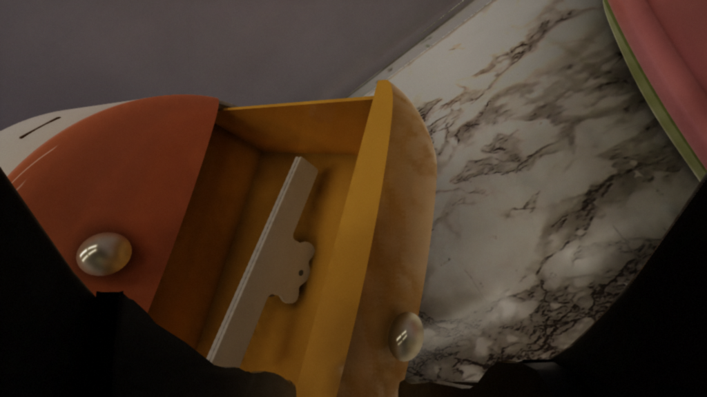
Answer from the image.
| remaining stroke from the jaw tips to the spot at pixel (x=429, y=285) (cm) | 18 |
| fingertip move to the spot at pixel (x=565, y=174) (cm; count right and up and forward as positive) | (+18, +4, +17) |
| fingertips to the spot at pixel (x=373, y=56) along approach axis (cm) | 34 |
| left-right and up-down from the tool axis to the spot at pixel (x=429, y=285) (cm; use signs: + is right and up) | (+7, -6) |
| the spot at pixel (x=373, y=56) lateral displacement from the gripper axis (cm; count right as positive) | +3 |
